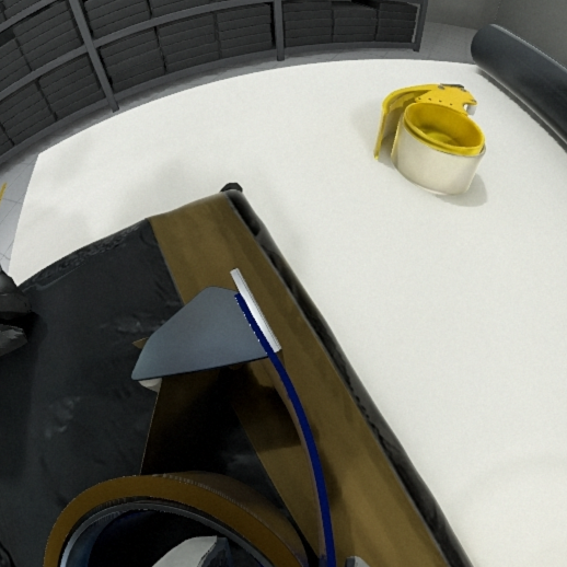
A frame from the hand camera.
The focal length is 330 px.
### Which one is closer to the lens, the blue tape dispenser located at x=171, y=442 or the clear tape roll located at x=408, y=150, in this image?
The blue tape dispenser.

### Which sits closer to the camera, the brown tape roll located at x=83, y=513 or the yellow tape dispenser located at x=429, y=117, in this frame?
The brown tape roll.

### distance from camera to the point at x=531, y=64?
33.0cm.

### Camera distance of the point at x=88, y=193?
30.0cm.

